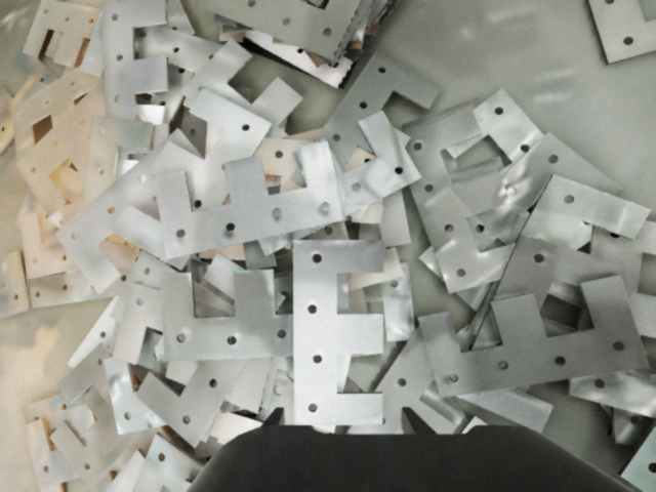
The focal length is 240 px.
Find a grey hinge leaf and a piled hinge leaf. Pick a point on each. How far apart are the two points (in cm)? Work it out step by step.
Grey hinge leaf: pixel (362, 333), depth ≈ 12.8 cm
Piled hinge leaf: pixel (138, 324), depth ≈ 14.7 cm
Offset in the image plane ≈ 13.7 cm
Depth offset = 14.7 − 12.8 = 1.9 cm
Total distance = √(offset in the image plane² + depth offset²) = √(13.7² + 1.9²) = 13.8 cm
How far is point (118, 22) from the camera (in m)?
0.161
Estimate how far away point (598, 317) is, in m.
0.123
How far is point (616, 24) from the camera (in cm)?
13.9
